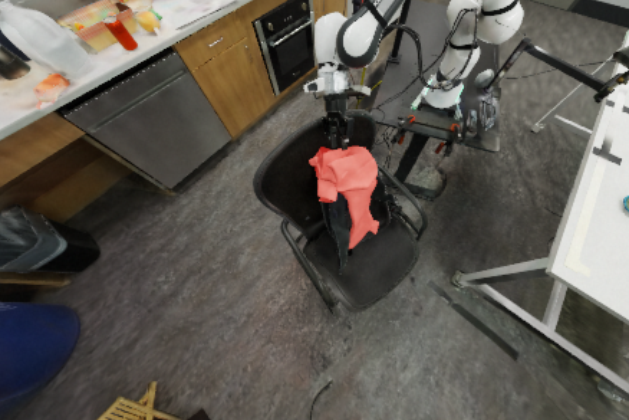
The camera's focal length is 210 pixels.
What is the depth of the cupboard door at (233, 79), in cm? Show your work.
Actual size: about 54.2 cm
Opposite edges: (217, 54), (256, 116)
Apparent size = sqrt((256 - 217)^2 + (116 - 54)^2) = 73 px
Depth = focal length * actual size / apparent size = 210 * 54.2 / 73 = 155.9 cm
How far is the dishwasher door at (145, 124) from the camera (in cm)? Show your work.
Actual size: about 69.6 cm
Opposite edges: (119, 82), (181, 179)
Apparent size = sqrt((181 - 119)^2 + (179 - 82)^2) = 115 px
Depth = focal length * actual size / apparent size = 210 * 69.6 / 115 = 127.1 cm
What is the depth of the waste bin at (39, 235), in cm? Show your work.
Actual size: about 35.4 cm
Opposite edges: (38, 213), (38, 271)
Apparent size = 271 - 213 = 58 px
Depth = focal length * actual size / apparent size = 210 * 35.4 / 58 = 128.2 cm
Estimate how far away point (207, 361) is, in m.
1.244
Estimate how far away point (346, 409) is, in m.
1.155
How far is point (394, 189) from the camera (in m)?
1.652
